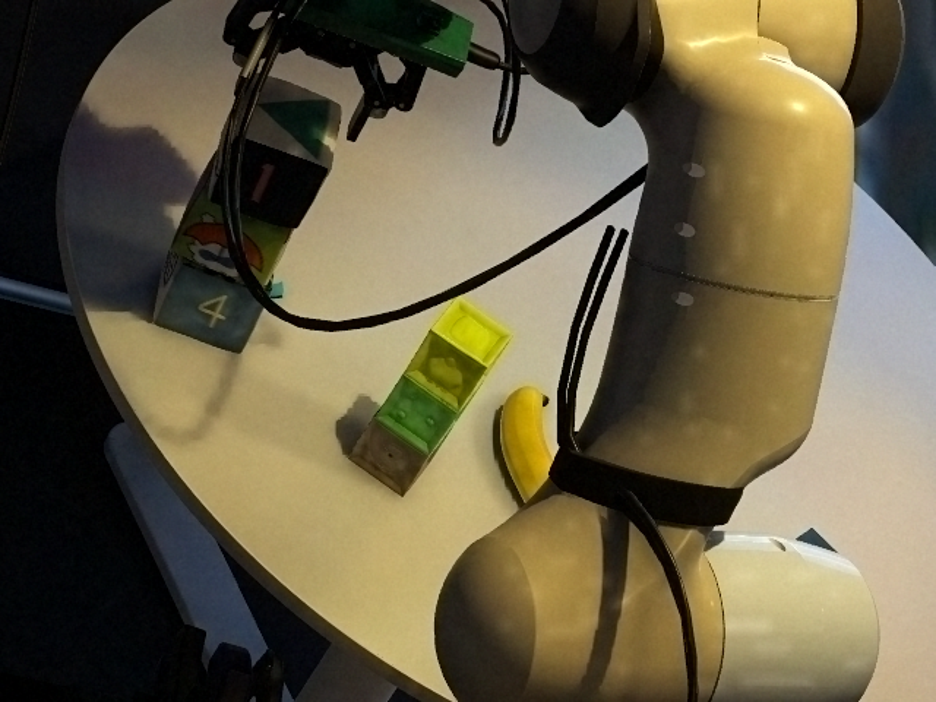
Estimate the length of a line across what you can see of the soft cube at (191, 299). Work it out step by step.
Physical span ≈ 8.6 cm
Opposite edges: (159, 283), (252, 330)
Span in pixels = √((252 − 159)² + (330 − 283)²) = 104 px
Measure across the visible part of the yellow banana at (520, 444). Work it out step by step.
Physical span ≈ 3.8 cm
Opposite edges: (501, 445), (546, 443)
Span in pixels = √((546 − 501)² + (445 − 443)²) = 45 px
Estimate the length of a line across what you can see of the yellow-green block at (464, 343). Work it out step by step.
Physical span ≈ 7.4 cm
Opposite edges: (431, 391), (485, 314)
Span in pixels = √((485 − 431)² + (391 − 314)²) = 94 px
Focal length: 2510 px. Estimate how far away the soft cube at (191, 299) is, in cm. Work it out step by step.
Distance from the camera = focal length × physical span / span in pixels = 2510 × 8.6 / 104 = 207.6 cm
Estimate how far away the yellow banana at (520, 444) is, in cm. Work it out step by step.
Distance from the camera = focal length × physical span / span in pixels = 2510 × 3.8 / 45 = 212.0 cm
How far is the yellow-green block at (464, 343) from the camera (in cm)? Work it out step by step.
Distance from the camera = focal length × physical span / span in pixels = 2510 × 7.4 / 94 = 197.6 cm
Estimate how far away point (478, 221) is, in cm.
232.7
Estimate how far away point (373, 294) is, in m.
2.189
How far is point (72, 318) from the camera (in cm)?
308.5
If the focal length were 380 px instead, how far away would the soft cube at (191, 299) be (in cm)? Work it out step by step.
Distance from the camera = focal length × physical span / span in pixels = 380 × 8.6 / 104 = 31.4 cm
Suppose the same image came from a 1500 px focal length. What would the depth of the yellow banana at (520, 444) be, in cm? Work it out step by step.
Distance from the camera = focal length × physical span / span in pixels = 1500 × 3.8 / 45 = 126.7 cm
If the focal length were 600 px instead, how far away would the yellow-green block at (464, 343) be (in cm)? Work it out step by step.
Distance from the camera = focal length × physical span / span in pixels = 600 × 7.4 / 94 = 47.2 cm
